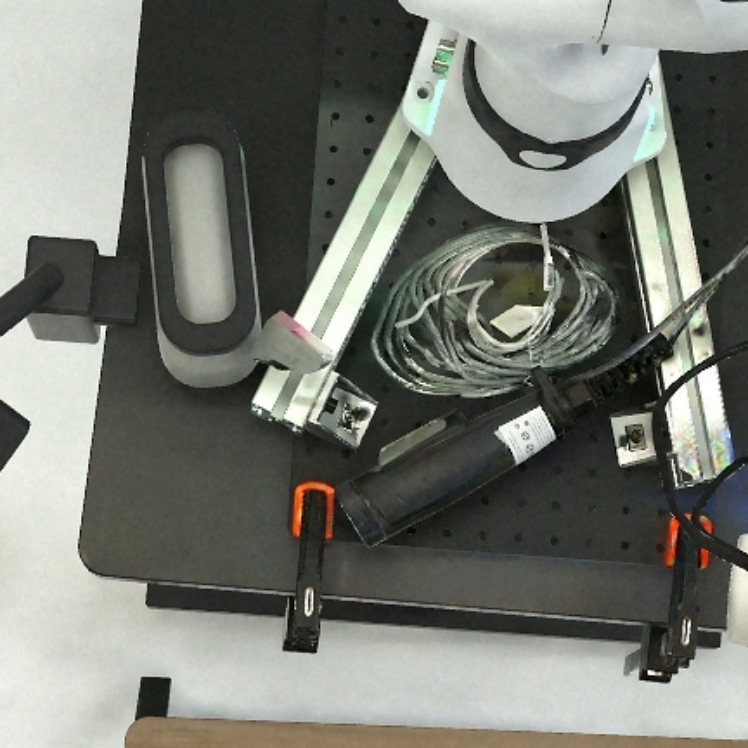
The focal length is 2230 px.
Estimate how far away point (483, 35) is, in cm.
125.7
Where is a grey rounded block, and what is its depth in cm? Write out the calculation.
Position in the image: (201, 257)
Opposite edges: (149, 131), (253, 368)
Size in the image = √((253 − 149)² + (368 − 131)²) = 259 px
Physical size ≈ 17.7 cm
Depth = focal length × physical size / size in the image = 2230 × 17.7 / 259 = 152.4 cm
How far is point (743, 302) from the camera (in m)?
1.627
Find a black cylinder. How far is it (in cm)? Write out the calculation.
Position in the image: (430, 480)
Opposite edges: (346, 513), (668, 341)
Size in the image = √((668 − 346)² + (513 − 341)²) = 365 px
Physical size ≈ 25.3 cm
Depth = focal length × physical size / size in the image = 2230 × 25.3 / 365 = 154.6 cm
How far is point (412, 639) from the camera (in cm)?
228.1
